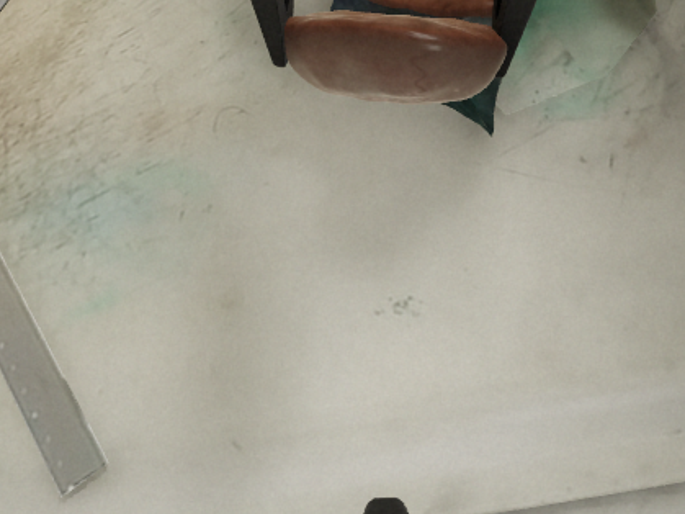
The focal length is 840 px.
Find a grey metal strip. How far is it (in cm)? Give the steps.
Location: (22, 352)
Endpoints: (5, 381), (53, 357)
Apparent size = √((53 - 5)² + (381 - 357)²) = 54 px
Actual size ≈ 1.5 cm
Depth = focal length · actual size / apparent size = 840 · 1.5 / 54 = 23.3 cm
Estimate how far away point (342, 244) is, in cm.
26.0
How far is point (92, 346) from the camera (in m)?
0.247
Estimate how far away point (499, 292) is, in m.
0.253
